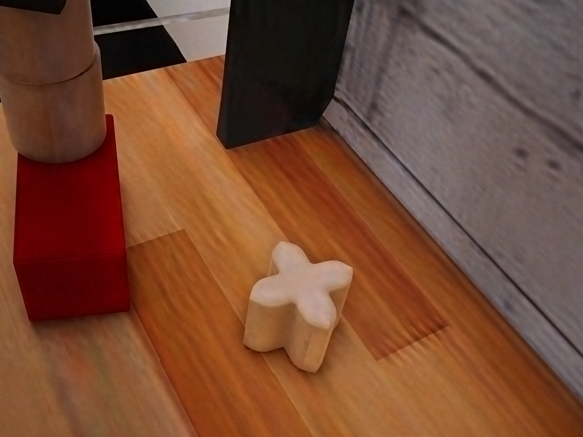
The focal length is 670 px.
* **distance from camera to the red block located at column 65, row 201:** 0.195m
* **closest between the surface at column 289, row 206 and the surface at column 406, row 434:** the surface at column 406, row 434
* **viewer distance to the surface at column 43, row 36:** 0.171m
* **depth reading for the surface at column 98, row 132:** 0.207m
* **Euclidean the surface at column 289, row 206–the red block located at column 65, row 201:** 0.083m
